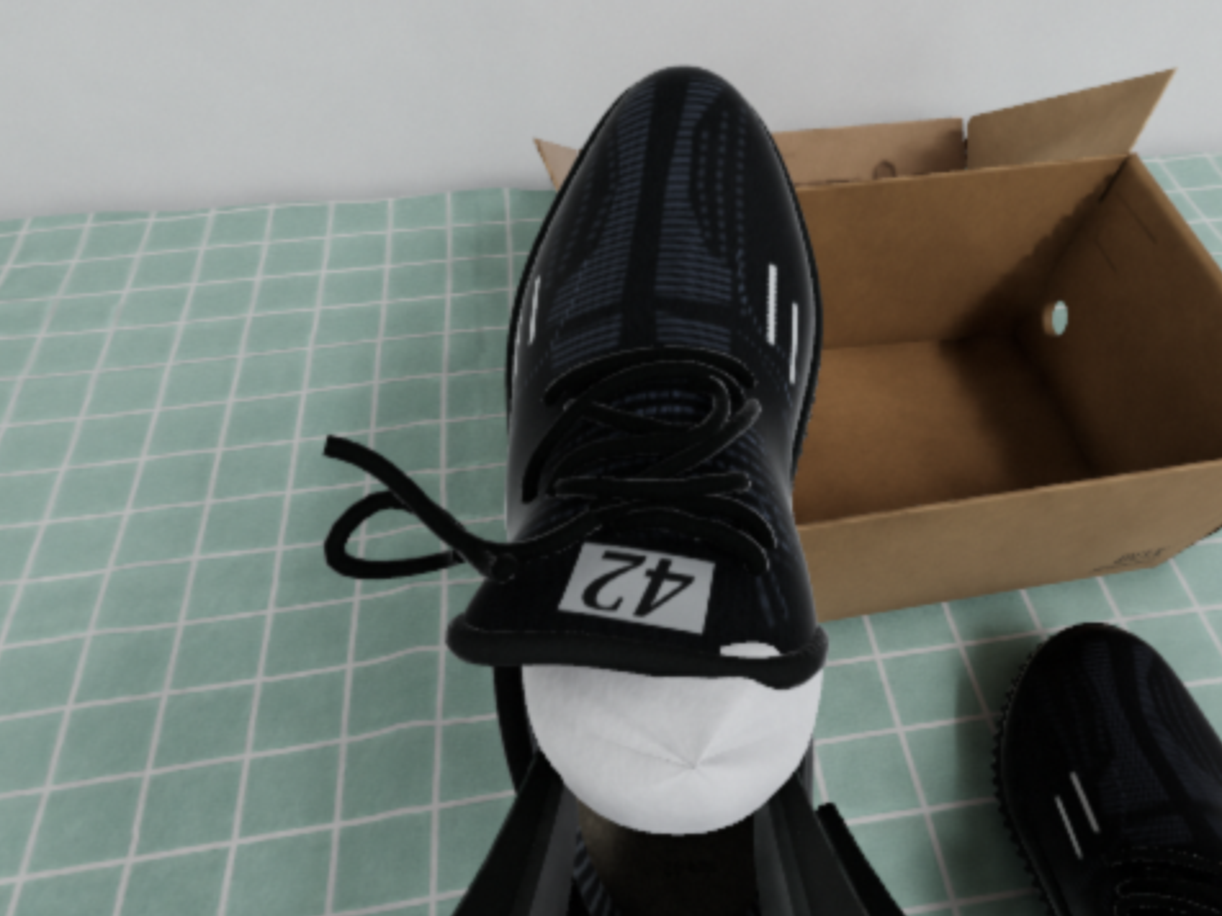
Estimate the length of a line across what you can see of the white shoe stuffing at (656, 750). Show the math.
Real span: about 4.1 cm
Edge pixels: (543, 749), (804, 752)
Span in pixels = sqrt((804 - 543)^2 + (752 - 749)^2) = 261 px
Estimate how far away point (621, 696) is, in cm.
9.8
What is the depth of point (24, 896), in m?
0.303
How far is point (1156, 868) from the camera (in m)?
0.249
